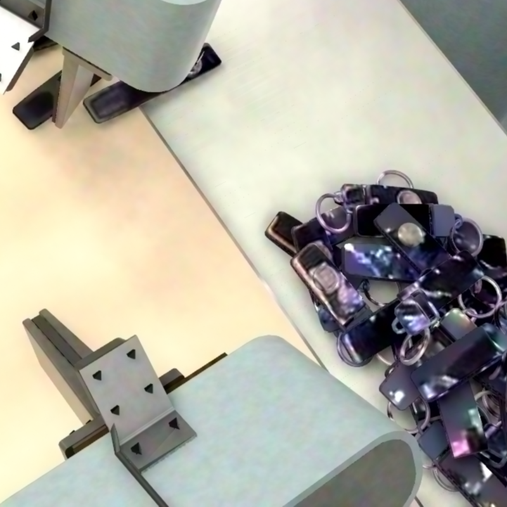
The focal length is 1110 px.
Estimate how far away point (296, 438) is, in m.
0.423
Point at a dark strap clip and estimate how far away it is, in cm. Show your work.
Position in the image: (395, 232)
Edge pixels: (398, 252), (423, 227)
Size in pixels = sqrt((423 - 398)^2 + (252 - 227)^2) = 35 px
True size: about 2.0 cm
Distance = focal length * true size / size in pixels = 1110 * 2.0 / 35 = 63.4 cm
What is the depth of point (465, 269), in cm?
60.6
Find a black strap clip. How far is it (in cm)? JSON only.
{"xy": [347, 201], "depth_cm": 64.1}
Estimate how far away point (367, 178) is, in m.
0.677
